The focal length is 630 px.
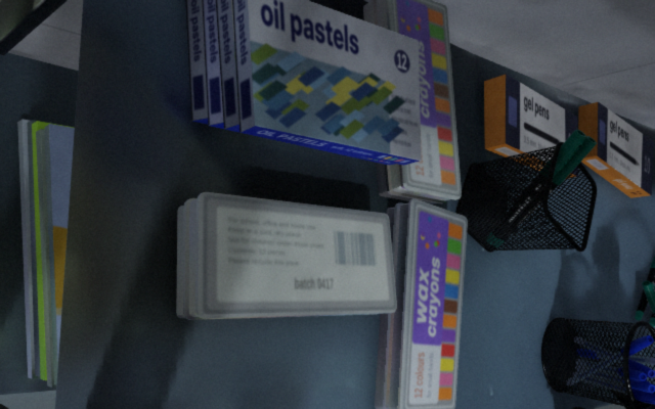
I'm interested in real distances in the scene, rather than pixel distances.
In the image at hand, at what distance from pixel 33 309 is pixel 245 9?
1.573 ft

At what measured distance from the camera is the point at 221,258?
0.38 m

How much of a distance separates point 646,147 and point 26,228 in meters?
0.80

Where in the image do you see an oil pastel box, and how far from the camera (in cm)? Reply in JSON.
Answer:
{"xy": [345, 76], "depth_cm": 42.0}

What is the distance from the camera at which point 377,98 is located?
43.9 cm

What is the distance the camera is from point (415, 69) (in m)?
0.47

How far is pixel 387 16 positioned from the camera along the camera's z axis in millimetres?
520

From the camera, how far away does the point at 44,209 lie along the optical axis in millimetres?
660

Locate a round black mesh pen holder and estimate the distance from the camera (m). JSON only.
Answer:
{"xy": [553, 359], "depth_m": 0.693}

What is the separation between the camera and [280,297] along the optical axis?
0.41 metres

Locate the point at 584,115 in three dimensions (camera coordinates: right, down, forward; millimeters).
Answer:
(327, -114, 794)

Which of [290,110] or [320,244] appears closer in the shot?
[290,110]

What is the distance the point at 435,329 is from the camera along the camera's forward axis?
0.52m

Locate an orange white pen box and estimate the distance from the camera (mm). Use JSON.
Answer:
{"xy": [623, 156], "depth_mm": 816}

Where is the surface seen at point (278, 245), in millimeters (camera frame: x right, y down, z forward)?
(-32, 27, 412)

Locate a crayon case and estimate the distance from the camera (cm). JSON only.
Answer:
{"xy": [416, 312], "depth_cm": 50.2}

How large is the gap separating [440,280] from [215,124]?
23.9 cm

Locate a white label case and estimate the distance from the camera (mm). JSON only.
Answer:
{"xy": [285, 252], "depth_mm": 415}

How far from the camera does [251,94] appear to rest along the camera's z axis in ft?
1.21

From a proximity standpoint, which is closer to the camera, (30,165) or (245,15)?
(245,15)

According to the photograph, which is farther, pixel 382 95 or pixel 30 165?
pixel 30 165

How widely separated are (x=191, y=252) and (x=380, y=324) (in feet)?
0.65
